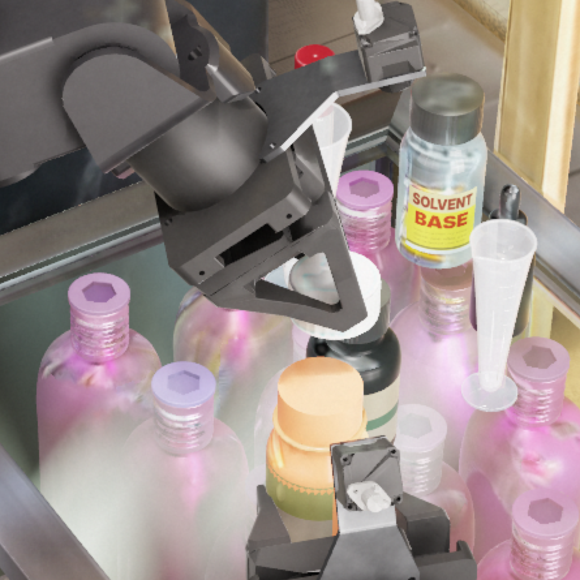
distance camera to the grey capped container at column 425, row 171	1.58 metres.
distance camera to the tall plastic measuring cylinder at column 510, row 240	1.49 metres.
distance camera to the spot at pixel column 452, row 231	1.61 metres.
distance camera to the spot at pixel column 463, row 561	1.20 metres.
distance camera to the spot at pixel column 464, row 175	1.58 metres.
